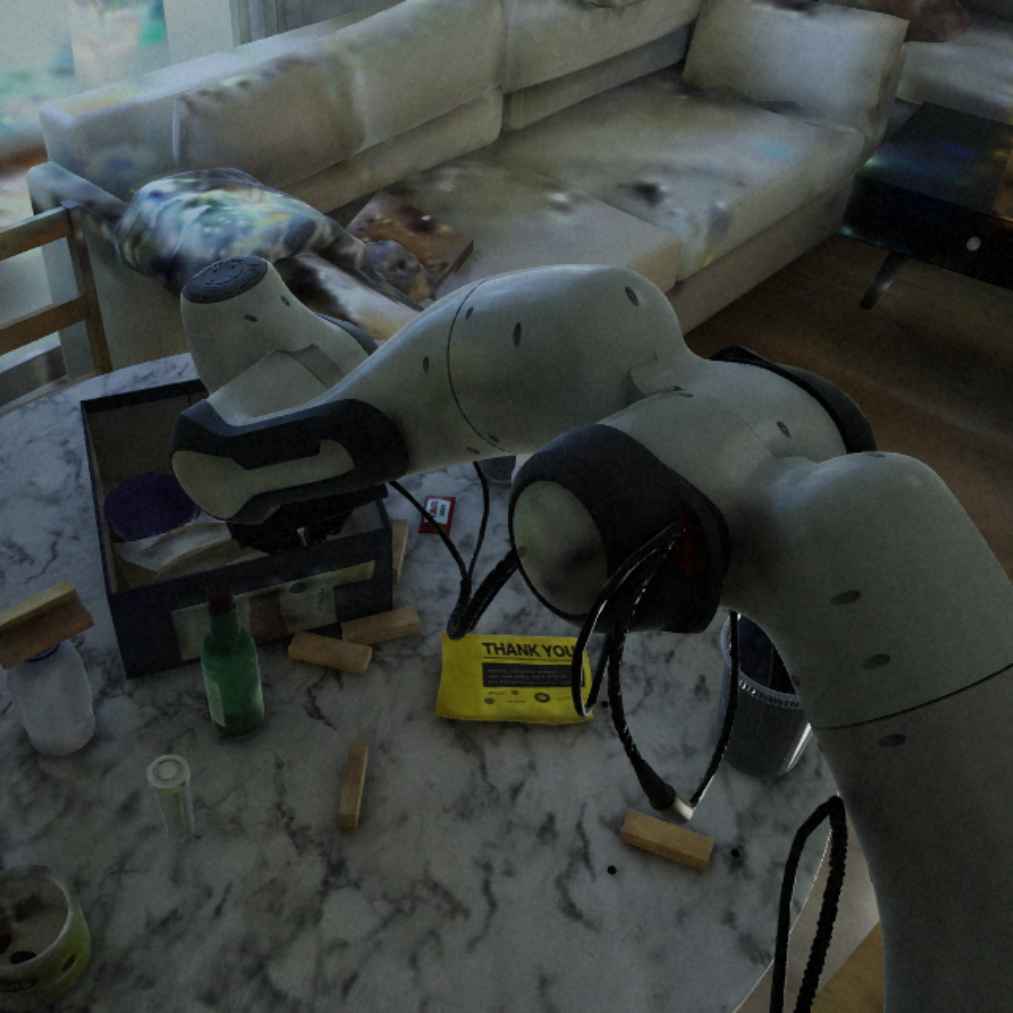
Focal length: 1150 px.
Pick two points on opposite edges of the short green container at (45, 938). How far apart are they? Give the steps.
Physical size ≈ 9.8 cm
Endpoints: (45, 866), (45, 1005)
Size in pixels = 1005 − 866 = 139 px
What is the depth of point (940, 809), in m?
0.485
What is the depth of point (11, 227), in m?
1.936
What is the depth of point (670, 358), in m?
0.617
